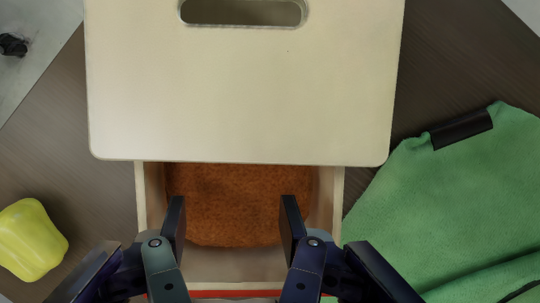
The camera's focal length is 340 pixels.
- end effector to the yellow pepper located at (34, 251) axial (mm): 37
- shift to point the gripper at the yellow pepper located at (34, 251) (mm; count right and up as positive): -145, -63
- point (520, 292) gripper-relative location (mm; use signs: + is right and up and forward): 234, -111, 45
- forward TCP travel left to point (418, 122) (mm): 96
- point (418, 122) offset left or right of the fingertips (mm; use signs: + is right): 150
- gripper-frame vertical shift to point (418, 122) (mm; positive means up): 18
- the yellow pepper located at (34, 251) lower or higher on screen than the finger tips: lower
